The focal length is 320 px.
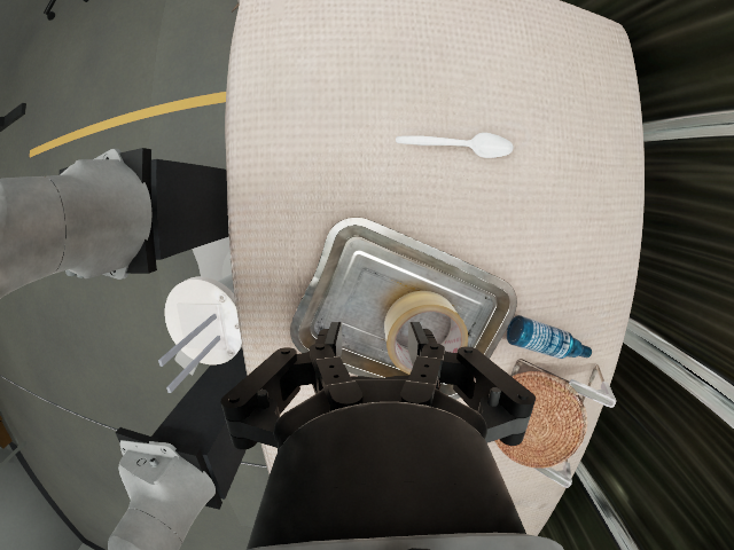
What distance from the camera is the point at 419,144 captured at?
342 mm

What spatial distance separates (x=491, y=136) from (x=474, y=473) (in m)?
0.366

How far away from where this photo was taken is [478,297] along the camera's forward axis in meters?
0.388

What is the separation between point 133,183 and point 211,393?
20.65 inches

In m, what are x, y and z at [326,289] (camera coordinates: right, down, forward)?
(-0.049, 0.017, 0.385)

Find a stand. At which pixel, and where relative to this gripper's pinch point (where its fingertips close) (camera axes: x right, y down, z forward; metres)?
(607, 400), offset (0.299, 0.117, 0.091)

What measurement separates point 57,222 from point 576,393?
2.036 ft

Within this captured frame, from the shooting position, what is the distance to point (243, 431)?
117 millimetres

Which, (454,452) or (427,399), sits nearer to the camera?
(454,452)

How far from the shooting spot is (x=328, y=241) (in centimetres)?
35.7

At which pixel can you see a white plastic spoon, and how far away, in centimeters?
(482, 141), 34.1 centimeters

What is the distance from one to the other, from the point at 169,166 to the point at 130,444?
526 millimetres

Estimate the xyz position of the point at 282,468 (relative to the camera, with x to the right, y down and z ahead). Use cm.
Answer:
(-2.2, 5.0, 7.1)

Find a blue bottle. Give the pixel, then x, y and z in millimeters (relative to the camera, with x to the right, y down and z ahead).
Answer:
[552,339], at (244, 85, 366)

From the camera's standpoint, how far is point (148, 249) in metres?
0.362

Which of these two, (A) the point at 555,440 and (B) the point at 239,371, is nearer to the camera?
(A) the point at 555,440

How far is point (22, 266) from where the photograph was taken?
0.165 metres

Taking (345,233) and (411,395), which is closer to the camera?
(411,395)

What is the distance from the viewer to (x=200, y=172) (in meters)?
0.475

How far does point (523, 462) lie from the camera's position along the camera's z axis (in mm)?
384
